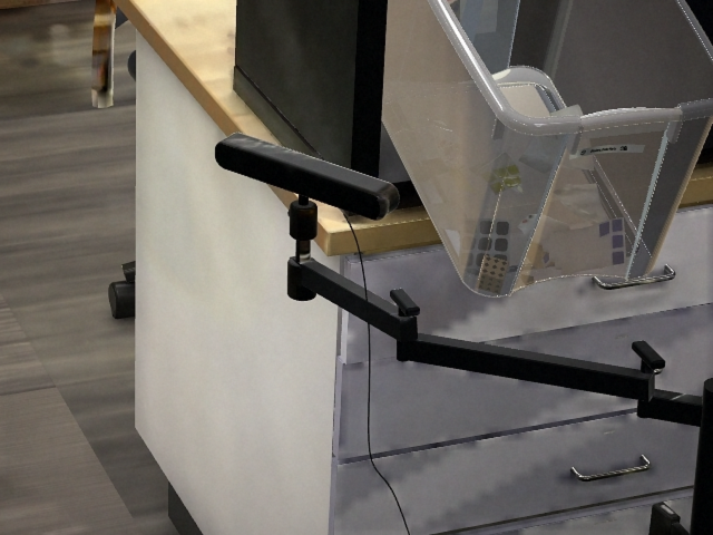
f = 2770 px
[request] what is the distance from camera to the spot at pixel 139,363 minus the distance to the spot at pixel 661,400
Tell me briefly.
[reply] Roughly 5.6 feet farther from the camera.
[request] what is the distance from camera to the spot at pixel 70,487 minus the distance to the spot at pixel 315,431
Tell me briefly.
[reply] Roughly 2.8 feet farther from the camera.
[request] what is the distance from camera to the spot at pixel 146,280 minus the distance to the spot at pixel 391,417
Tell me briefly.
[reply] Roughly 2.2 feet farther from the camera.
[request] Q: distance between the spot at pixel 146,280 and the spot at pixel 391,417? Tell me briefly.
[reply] 2.6 feet
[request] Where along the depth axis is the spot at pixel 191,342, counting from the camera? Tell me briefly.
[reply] I'd estimate 12.9 feet.
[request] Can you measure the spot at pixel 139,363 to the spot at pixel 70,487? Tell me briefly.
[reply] About 0.9 feet apart.
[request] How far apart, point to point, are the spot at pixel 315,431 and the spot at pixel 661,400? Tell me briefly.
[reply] Roughly 3.4 feet.
